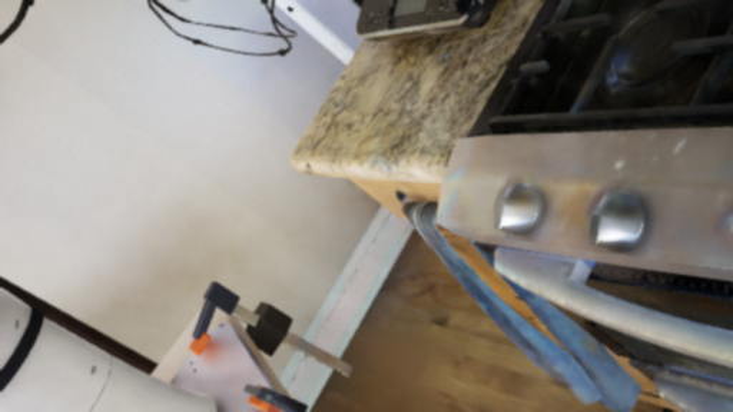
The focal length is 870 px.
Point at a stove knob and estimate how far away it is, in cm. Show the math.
Position in the image: (623, 235)
Endpoints: (610, 250), (629, 193)
Apparent span = sqrt((629 - 610)^2 + (250 - 193)^2) = 60 px
Real span: about 4.7 cm
Distance from the camera = focal length * real span / apparent span = 870 * 4.7 / 60 = 68.2 cm
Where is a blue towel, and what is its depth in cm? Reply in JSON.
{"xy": [622, 392], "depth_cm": 123.7}
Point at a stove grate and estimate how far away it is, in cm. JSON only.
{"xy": [722, 65], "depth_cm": 67.8}
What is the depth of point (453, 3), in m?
1.04
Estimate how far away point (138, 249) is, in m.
2.32
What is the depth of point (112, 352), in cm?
129.6
